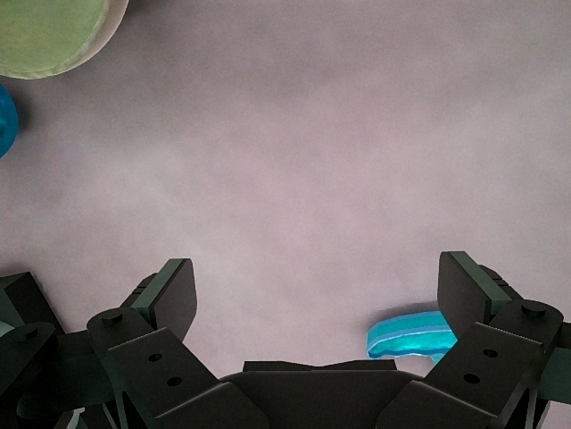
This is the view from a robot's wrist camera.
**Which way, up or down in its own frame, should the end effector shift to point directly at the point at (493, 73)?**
Move up.

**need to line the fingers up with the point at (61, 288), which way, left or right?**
Left, that's it.

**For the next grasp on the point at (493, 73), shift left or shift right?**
Right, judging by the image.

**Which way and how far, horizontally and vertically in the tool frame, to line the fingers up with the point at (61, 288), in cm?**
The gripper should go 19.8cm left and 8.8cm down.

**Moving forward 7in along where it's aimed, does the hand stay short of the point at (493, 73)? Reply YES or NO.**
NO.

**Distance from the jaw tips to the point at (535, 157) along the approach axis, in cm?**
9.0cm ahead.

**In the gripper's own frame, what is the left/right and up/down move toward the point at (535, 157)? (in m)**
The gripper should go 0.119m right and 0.029m up.

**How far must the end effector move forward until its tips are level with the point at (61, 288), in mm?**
It's 155mm.

